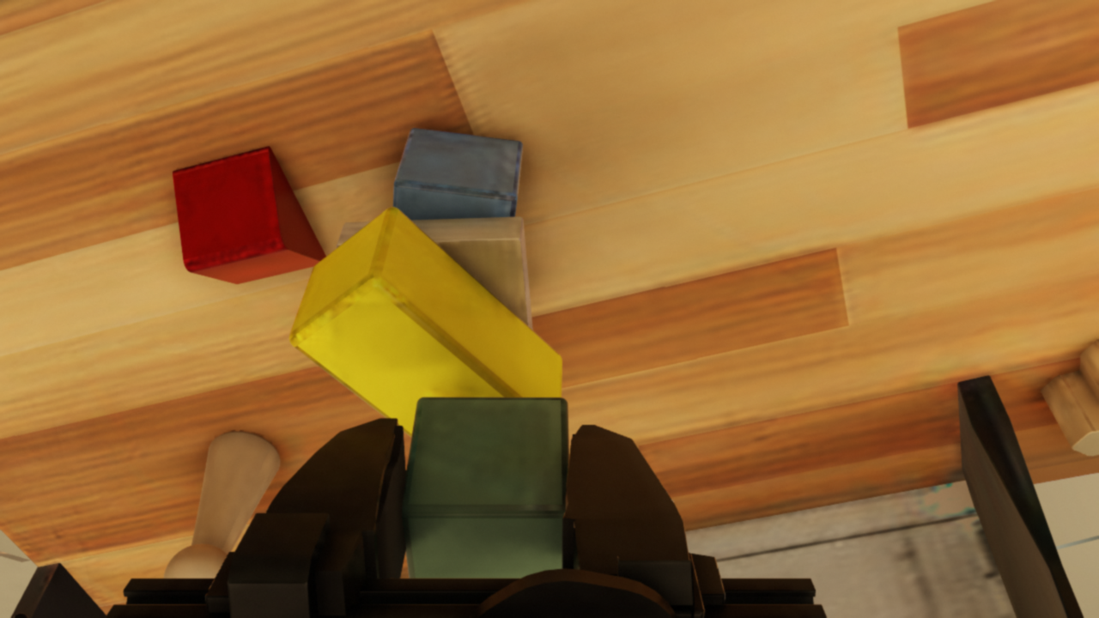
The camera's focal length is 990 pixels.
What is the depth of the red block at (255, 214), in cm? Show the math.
Real size: about 3.2 cm
Edge pixels: (180, 234), (299, 204)
Size in pixels = sqrt((299 - 180)^2 + (234 - 204)^2) = 123 px
Depth = focal length * real size / size in pixels = 990 * 3.2 / 123 = 25.8 cm
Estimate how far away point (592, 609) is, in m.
0.124
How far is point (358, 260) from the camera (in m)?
0.214
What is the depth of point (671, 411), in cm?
31.6
